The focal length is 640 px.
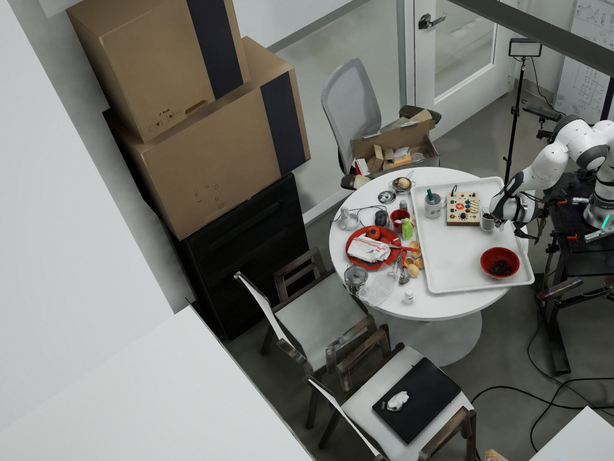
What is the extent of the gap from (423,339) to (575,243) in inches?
41.33

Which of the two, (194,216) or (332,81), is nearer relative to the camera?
(194,216)

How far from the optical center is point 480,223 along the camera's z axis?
2.995 meters

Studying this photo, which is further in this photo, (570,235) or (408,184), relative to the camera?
(408,184)

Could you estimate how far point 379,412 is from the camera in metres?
2.834

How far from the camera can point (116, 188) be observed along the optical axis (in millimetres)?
3042

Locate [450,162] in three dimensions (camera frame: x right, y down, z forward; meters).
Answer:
(0.962, -0.456, 4.314)

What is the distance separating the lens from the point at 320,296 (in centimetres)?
328.3

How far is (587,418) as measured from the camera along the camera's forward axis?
92.27 inches

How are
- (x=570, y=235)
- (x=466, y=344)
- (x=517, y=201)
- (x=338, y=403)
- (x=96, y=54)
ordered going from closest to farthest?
1. (x=96, y=54)
2. (x=517, y=201)
3. (x=570, y=235)
4. (x=338, y=403)
5. (x=466, y=344)

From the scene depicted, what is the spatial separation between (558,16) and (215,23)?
2.611 meters

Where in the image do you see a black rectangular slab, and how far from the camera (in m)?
(423, 382), 2.863 m

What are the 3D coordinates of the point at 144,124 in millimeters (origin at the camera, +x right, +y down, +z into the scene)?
(-633, -412, 2504)

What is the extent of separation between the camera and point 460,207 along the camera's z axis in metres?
3.035

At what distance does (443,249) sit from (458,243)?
0.246ft

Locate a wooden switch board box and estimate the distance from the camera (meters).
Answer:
(461,212), 3.016 meters

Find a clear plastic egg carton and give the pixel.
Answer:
(381, 282)

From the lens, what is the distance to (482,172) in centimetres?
421.2

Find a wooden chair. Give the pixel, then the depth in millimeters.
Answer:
(381, 377), 2939 millimeters

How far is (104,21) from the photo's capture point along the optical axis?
2254mm

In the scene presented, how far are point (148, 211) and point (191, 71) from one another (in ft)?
3.174

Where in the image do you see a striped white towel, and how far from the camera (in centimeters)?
[378,249], 287.9 centimeters
